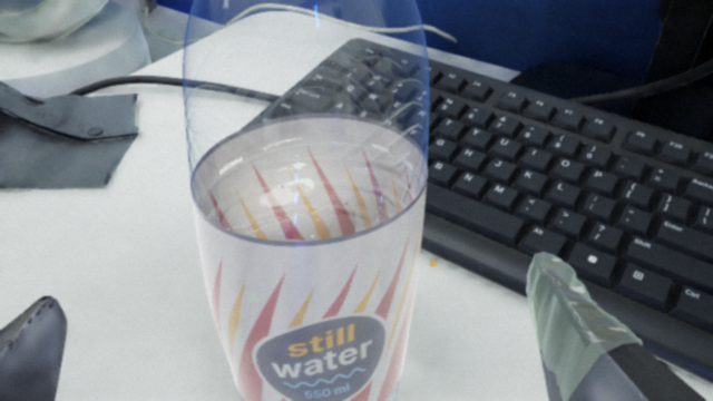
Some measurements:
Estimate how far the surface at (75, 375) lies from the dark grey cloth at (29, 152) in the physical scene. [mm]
178
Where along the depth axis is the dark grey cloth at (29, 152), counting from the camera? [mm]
372
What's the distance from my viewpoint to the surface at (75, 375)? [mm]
260
